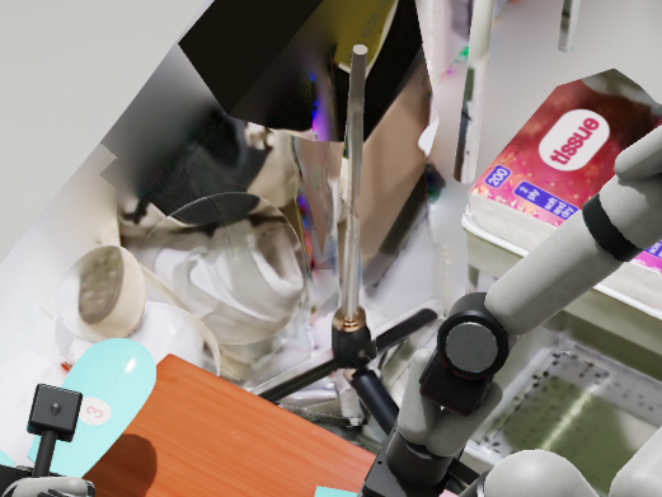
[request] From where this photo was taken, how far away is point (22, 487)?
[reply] 3.52 meters
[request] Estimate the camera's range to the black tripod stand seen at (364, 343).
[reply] 4.28 meters
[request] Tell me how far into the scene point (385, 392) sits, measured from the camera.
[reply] 4.26 meters
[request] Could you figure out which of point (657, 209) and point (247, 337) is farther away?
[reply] point (247, 337)
